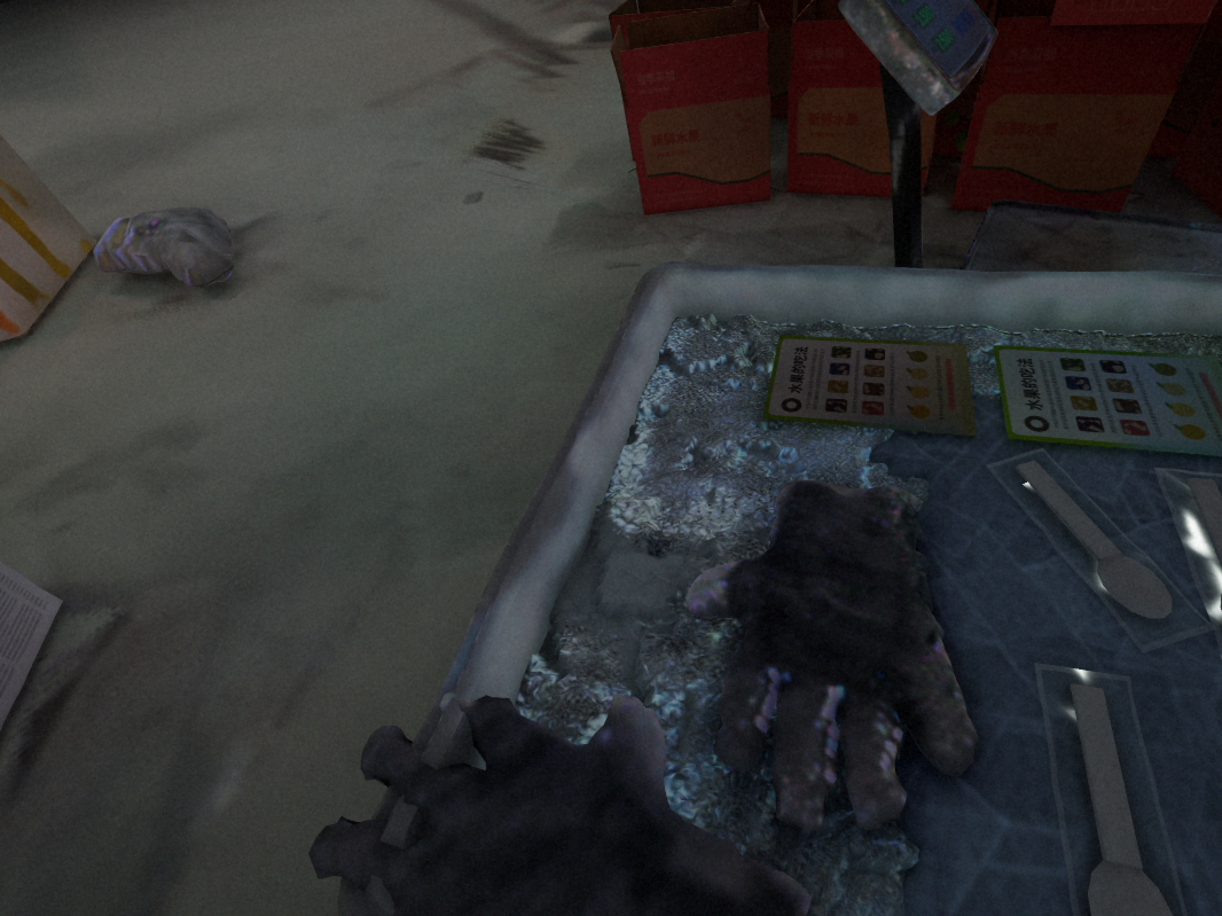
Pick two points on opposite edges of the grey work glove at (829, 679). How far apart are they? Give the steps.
Real size ≈ 15.6 cm
Edge pixels: (781, 487), (867, 829)
Size in the image = √((867 - 781)² + (829 - 487)²) = 353 px
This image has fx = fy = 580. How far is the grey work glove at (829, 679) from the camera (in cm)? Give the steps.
Distance from the camera = focal length × real size / size in the image = 580 × 15.6 / 353 = 25.6 cm
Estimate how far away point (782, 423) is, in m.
0.386
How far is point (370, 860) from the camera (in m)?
0.213
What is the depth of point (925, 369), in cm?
39.1
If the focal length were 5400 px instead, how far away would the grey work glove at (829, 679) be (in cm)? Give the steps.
Distance from the camera = focal length × real size / size in the image = 5400 × 15.6 / 353 = 238.6 cm
